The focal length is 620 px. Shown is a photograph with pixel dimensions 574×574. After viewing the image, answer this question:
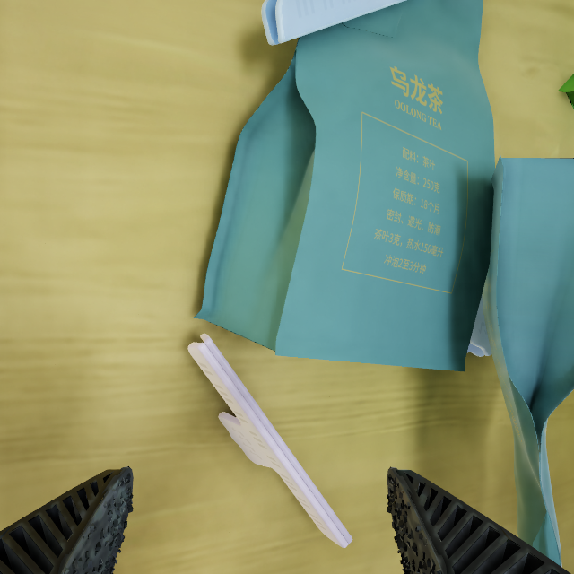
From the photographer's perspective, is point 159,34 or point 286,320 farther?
point 159,34

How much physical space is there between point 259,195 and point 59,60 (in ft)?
0.36

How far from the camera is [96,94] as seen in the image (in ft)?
0.97

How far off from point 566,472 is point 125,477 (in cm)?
48.7

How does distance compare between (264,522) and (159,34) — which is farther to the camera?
(264,522)

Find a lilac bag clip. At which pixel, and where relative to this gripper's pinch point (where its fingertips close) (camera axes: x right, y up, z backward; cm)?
(256, 435), offset (-1.0, -3.8, -18.4)

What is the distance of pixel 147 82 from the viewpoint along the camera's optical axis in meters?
0.31

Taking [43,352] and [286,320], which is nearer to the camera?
[286,320]

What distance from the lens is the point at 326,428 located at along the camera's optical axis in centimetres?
39.1

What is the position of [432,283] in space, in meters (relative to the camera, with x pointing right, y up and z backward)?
(0.076, 0.002, -0.324)

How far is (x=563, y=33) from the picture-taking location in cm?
44.1

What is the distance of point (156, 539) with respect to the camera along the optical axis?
13.60 inches

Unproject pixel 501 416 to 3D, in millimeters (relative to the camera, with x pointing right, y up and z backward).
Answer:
(162, -97, -469)

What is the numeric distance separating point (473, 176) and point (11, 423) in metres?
0.27

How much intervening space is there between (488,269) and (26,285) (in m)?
0.25

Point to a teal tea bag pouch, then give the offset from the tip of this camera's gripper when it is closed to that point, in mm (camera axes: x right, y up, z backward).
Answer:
(338, 273), offset (29, 44, -141)

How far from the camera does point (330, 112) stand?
27.3 centimetres

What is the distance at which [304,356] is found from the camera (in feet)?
0.90

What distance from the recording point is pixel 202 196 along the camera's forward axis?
0.33 metres
